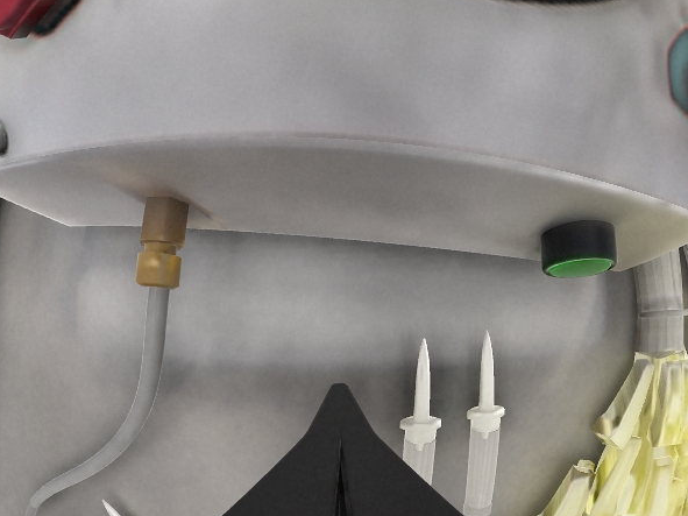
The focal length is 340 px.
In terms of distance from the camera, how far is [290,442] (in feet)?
0.39

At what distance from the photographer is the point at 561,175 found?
6.5 centimetres

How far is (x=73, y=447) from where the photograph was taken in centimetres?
11.1

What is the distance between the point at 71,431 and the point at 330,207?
16.0 centimetres

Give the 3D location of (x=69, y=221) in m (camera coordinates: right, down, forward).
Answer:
(-0.111, -0.016, 0.107)

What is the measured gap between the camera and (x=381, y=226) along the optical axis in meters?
0.10

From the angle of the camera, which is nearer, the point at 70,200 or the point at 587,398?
the point at 70,200

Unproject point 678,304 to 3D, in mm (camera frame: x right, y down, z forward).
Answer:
(163, 19, 110)

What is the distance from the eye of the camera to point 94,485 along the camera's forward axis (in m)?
0.11

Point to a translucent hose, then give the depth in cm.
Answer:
[150,377], 8.4 cm

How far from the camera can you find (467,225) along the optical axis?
0.10 meters

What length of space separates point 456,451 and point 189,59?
0.15m

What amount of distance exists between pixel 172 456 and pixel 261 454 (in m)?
0.04

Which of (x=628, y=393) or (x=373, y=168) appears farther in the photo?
(x=628, y=393)

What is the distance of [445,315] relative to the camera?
5.00 inches

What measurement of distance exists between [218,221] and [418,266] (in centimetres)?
7.5

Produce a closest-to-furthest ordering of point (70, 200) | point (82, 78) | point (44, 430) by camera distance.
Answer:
point (82, 78) < point (70, 200) < point (44, 430)

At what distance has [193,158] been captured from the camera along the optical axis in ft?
0.21
